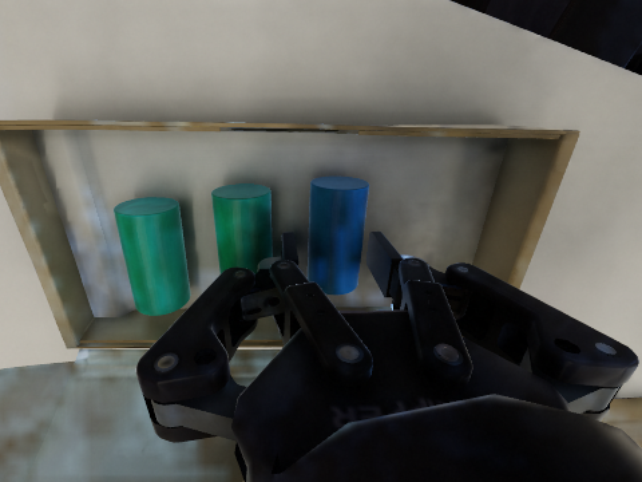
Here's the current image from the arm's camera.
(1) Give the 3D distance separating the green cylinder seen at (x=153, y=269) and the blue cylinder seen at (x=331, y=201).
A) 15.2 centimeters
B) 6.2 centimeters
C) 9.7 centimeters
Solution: C) 9.7 centimeters
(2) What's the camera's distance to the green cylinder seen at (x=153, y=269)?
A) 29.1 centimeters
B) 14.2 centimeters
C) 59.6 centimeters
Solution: B) 14.2 centimeters
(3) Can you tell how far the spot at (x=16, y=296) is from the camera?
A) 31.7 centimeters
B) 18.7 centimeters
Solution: B) 18.7 centimeters
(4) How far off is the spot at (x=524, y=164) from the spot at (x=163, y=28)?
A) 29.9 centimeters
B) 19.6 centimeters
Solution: B) 19.6 centimeters
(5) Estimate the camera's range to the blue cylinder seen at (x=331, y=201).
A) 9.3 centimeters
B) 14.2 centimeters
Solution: B) 14.2 centimeters
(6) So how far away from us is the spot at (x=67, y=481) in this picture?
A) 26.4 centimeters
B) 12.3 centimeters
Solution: B) 12.3 centimeters
